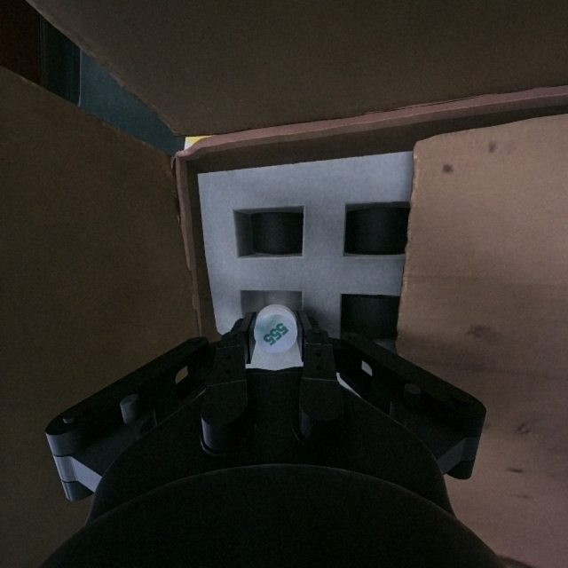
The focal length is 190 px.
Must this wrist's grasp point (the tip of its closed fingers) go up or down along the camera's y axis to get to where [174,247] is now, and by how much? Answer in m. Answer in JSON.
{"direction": "up", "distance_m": 0.061}

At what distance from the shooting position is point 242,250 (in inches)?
6.72

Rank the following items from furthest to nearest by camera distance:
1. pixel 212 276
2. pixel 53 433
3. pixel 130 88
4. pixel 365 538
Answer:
pixel 212 276 > pixel 130 88 > pixel 53 433 > pixel 365 538

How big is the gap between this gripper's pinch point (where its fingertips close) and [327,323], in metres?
0.043

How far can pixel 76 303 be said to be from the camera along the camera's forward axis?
94 mm

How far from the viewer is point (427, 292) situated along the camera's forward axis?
0.409 ft

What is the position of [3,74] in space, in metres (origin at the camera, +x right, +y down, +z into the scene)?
(-0.104, -0.078, 0.072)

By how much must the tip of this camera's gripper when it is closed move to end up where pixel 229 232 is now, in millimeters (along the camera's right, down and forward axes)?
(-39, -75, 11)

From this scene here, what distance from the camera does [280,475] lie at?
0.86 inches

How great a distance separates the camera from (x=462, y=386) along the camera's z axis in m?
0.132

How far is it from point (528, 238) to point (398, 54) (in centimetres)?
11.7

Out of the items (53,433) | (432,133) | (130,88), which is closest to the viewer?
(53,433)

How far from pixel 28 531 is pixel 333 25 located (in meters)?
0.238

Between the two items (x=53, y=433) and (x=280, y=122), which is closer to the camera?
(x=53, y=433)

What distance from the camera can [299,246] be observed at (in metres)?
0.166

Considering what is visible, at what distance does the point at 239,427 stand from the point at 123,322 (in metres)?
0.108

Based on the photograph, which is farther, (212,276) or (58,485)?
(212,276)

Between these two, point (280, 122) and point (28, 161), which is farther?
point (280, 122)

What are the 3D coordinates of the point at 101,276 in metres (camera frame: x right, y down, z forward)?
(-0.098, -0.004, 0.104)

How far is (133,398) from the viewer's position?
0.065 m

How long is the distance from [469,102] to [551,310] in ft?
0.409

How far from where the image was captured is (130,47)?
8.4cm

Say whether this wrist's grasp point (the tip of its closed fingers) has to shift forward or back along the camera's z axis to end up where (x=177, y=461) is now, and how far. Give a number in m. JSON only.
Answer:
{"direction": "back", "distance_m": 0.102}

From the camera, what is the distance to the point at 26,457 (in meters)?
0.080

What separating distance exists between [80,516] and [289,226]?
20.6 centimetres

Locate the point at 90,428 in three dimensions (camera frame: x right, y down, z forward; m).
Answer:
(-0.057, 0.043, 0.057)

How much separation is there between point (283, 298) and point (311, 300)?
7.2cm
